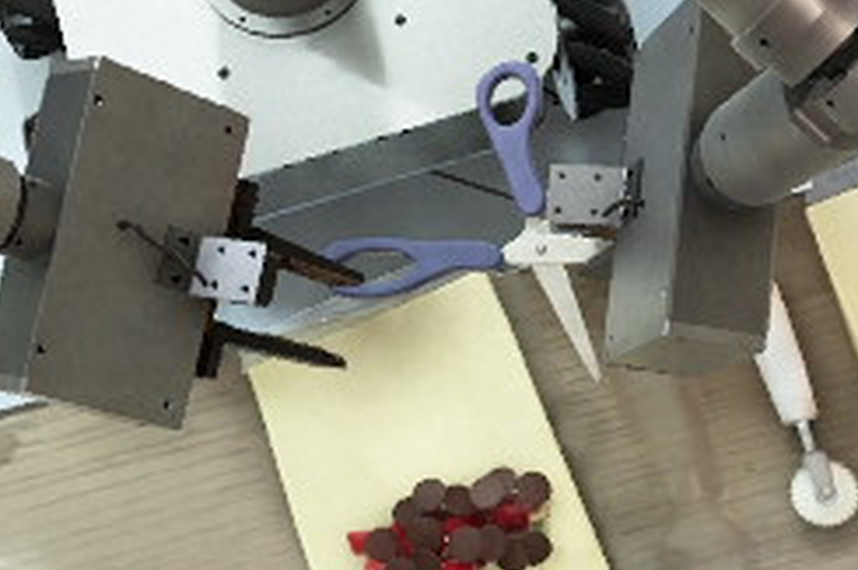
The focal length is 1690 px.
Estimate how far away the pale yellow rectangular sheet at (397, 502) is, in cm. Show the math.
Actual span ≈ 16.3 cm
Edge pixels: (301, 537), (556, 446)
Apparent span = √((556 - 301)² + (537 - 446)²) = 271 px
Depth = focal length × actual span / apparent span = 1690 × 16.3 / 271 = 101.6 cm
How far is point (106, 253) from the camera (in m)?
0.73
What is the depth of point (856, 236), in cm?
102.7
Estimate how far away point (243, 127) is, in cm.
77.5
